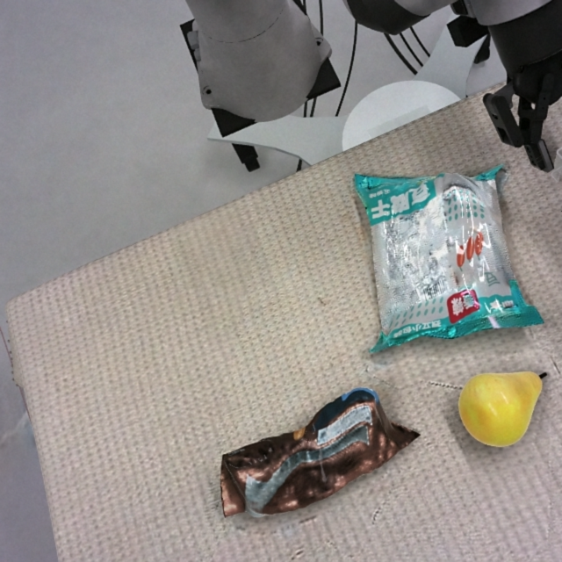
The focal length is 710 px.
real length of the brown snack bag at (279, 466), in cm? No need to be exact.
19 centimetres
For my lab report, what is the width of the brown snack bag at (279, 466), in cm? No need to be exact.
7 centimetres
Let me know the depth of the teal snack bag at (417, 224). Report lengths in cm. No need to be exact.
80 centimetres
How far back from the lens is the brown snack bag at (279, 466), in cm? No need to be exact.
71 centimetres
What's the depth to the yellow pear at (506, 410), in cm? No need to be exact.
67 centimetres
